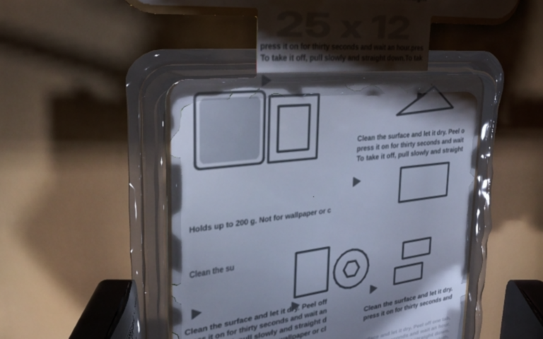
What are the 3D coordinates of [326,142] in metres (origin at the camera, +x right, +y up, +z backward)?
(0.012, 0.006, -0.133)

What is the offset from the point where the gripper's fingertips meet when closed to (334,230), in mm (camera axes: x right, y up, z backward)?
(4, 15, -3)

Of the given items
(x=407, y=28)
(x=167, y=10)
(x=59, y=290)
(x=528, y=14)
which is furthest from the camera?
(x=59, y=290)

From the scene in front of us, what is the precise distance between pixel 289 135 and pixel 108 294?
1.86 inches

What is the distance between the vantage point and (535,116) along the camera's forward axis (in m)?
0.166

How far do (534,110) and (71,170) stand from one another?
0.127 meters

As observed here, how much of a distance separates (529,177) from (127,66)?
113 millimetres

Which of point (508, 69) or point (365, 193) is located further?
point (508, 69)

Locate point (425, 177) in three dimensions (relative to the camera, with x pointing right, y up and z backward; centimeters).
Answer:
(3.7, -0.2, -14.9)

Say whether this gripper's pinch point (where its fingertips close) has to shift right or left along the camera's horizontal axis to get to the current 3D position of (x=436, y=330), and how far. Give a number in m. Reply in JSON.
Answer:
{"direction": "right", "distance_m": 0.033}

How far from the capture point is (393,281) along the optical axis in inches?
5.94

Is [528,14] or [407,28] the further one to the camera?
[528,14]

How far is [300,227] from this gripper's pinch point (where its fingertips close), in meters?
0.017

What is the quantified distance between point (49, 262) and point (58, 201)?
19mm

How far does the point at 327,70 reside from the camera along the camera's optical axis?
0.129m

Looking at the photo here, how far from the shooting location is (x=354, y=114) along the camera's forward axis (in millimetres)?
135

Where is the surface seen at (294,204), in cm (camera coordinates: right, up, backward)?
(0.5, -0.7, -13.3)

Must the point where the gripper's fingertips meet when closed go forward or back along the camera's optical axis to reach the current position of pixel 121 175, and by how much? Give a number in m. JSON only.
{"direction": "forward", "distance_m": 0.038}

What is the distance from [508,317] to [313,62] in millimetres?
64

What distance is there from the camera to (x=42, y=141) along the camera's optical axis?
0.172 m

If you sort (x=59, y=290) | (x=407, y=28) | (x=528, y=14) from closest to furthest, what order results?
1. (x=407, y=28)
2. (x=528, y=14)
3. (x=59, y=290)

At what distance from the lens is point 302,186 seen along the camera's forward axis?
133 millimetres

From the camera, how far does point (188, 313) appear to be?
126mm

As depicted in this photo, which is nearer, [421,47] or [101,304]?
[101,304]

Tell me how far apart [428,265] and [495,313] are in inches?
1.53

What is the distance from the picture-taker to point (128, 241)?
0.178 m

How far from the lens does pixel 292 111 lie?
0.418ft
